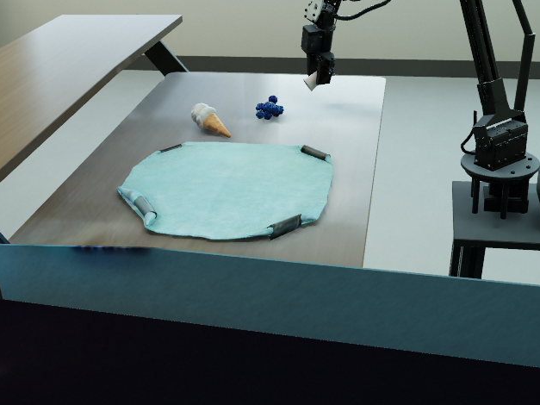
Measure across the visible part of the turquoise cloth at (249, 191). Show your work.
Physical size ≈ 30.7 cm
Endpoints: (116, 188), (328, 193)
Size in the image = √((328 - 116)² + (193 - 188)²) = 212 px
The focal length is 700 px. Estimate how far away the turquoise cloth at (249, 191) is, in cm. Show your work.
Distance = focal length × physical size / size in the image = 700 × 30.7 / 212 = 101.4 cm
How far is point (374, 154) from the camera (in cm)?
111.9
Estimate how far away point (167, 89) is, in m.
1.480
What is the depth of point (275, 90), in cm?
143.0
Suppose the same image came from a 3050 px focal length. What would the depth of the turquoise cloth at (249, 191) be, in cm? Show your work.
Distance = focal length × physical size / size in the image = 3050 × 30.7 / 212 = 441.7 cm
